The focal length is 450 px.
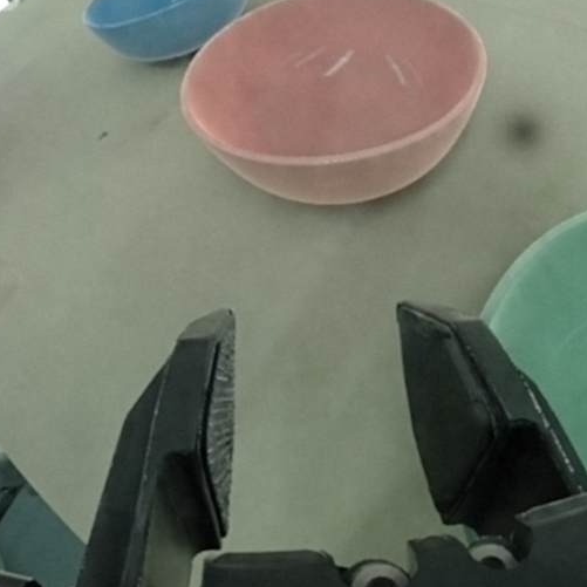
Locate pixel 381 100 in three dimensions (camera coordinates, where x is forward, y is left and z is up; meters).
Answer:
(0.222, -0.048, 0.102)

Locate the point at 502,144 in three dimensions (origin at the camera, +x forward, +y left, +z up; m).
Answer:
(0.201, -0.105, 0.072)

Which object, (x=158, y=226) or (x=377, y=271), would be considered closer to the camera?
(x=377, y=271)

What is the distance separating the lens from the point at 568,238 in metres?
0.12

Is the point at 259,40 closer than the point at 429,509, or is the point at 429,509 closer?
the point at 429,509

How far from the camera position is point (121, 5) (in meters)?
0.30

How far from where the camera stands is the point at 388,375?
164mm

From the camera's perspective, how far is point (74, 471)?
0.17m

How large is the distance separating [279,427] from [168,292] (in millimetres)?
82

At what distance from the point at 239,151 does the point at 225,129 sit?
0.201 ft

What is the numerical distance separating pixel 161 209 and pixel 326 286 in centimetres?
10.1

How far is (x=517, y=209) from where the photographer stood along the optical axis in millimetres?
183

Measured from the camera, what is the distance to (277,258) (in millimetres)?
198

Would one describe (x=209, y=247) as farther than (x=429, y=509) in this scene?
Yes

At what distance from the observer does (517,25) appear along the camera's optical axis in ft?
0.80

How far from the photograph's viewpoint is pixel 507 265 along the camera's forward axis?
173 millimetres

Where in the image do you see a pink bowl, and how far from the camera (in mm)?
(396, 81), 218 mm

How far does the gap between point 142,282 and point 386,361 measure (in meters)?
0.12
